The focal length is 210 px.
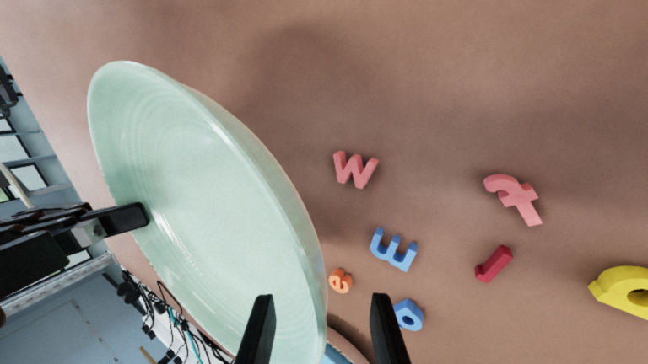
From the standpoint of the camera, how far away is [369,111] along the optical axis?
159 mm

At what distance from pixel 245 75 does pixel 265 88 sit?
0.087 feet

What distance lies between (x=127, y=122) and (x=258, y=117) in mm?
105

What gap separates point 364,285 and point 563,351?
0.152 m

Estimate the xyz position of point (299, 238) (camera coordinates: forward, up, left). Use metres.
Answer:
(0.069, -0.019, 0.008)

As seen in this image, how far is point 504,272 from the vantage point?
15.3 cm

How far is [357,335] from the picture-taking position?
0.268m

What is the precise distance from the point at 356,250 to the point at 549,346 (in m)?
0.158

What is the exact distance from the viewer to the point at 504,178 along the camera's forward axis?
12.6 cm

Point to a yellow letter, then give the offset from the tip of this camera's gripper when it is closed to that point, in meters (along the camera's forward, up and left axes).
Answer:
[614, 283], offset (0.025, -0.004, -0.164)

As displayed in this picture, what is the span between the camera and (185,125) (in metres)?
0.119

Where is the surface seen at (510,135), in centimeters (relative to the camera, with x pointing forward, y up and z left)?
(12.4, 2.8, -11.1)

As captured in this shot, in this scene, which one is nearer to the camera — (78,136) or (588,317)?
(588,317)

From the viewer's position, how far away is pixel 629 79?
9.6 centimetres

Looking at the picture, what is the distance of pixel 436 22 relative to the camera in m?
0.122

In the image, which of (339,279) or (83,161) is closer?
(339,279)

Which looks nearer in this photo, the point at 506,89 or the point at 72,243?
the point at 506,89

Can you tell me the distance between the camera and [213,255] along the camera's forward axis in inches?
6.74

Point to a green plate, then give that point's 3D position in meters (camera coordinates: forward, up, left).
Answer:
(231, 195), at (0.123, -0.008, 0.055)
